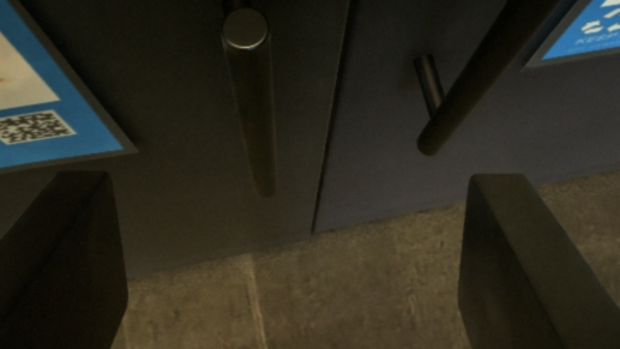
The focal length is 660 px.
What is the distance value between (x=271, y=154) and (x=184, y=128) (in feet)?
0.236

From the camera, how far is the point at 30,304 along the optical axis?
62 millimetres

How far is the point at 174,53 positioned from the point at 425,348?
0.557m

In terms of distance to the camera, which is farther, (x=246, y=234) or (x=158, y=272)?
(x=158, y=272)

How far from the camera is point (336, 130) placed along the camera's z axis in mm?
357

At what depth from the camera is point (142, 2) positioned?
0.626 ft

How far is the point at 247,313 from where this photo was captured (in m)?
0.710

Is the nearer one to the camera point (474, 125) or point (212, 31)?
point (212, 31)

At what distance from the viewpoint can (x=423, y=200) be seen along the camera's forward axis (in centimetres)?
63.9

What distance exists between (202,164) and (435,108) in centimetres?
14.3

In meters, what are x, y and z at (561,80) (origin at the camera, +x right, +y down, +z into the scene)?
(0.138, -0.051, 0.358)

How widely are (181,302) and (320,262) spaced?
0.157 metres

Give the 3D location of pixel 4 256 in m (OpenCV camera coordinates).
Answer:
(-0.030, 0.008, 0.065)

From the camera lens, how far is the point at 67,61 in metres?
0.215

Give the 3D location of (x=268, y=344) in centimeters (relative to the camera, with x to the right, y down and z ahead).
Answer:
(-4.5, 18.2, 70.2)

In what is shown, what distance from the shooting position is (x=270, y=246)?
70.2 centimetres

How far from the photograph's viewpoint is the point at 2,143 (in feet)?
0.864

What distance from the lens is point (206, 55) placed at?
0.764ft

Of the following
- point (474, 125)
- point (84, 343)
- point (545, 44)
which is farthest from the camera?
point (474, 125)

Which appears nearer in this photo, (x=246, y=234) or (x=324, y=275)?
(x=246, y=234)

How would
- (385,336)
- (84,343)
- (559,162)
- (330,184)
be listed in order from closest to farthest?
1. (84,343)
2. (330,184)
3. (559,162)
4. (385,336)

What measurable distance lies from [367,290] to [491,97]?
15.70 inches

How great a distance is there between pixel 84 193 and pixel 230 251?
0.604 metres
